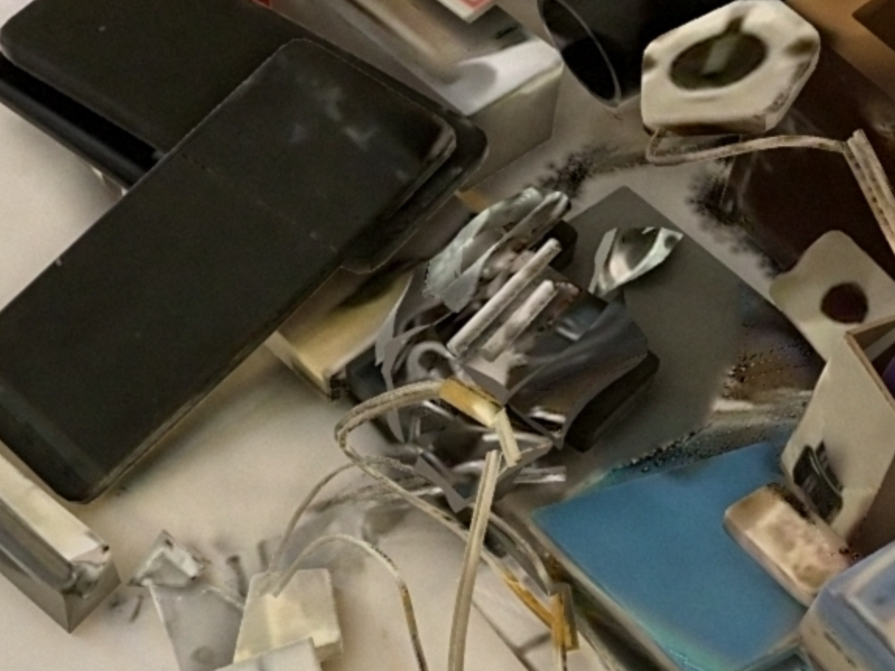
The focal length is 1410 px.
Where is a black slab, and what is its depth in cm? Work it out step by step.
Location: (182, 316)
Opposite edges: (5, 445), (387, 87)
Apparent size = √((387 - 5)² + (445 - 87)²) = 524 px
Actual size ≈ 16.6 cm
Distance = focal length × actual size / apparent size = 1410 × 16.6 / 524 = 44.7 cm
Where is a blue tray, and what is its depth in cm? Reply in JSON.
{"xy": [671, 567], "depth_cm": 41.8}
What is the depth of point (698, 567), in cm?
41.9
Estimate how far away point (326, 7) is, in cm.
50.1
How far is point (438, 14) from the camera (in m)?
0.502
